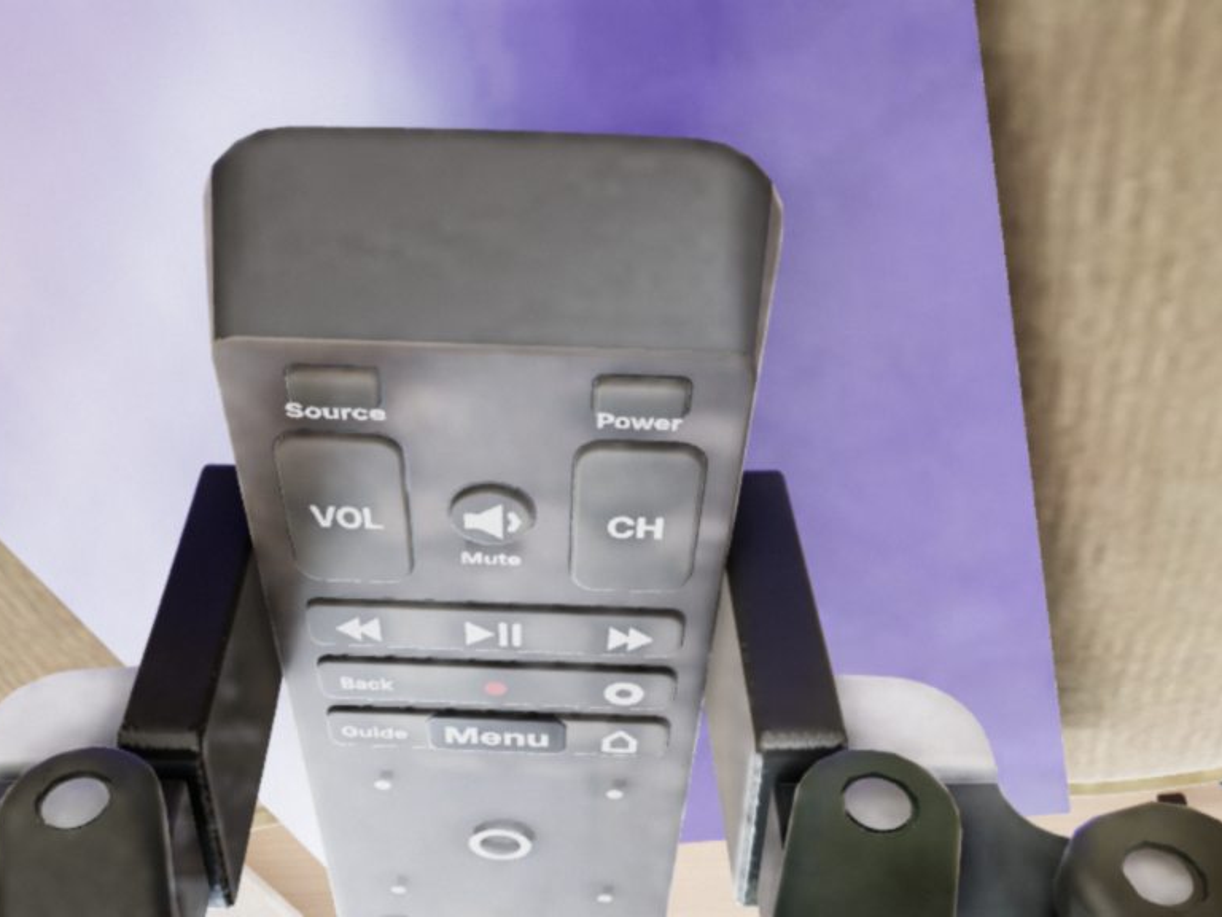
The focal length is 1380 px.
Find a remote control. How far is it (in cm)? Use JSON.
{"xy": [439, 459], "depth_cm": 11.5}
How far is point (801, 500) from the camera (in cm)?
19.7
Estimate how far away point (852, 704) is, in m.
0.114
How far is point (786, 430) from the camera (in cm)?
18.6
